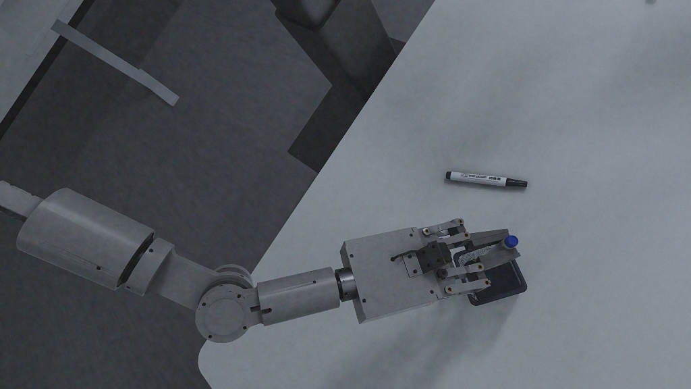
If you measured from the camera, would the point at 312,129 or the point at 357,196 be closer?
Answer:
The point at 357,196
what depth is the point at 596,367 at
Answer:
49.4 centimetres
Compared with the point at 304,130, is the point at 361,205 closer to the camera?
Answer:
Yes
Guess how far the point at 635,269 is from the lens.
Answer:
50.7 centimetres
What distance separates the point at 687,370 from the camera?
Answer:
45.6 centimetres
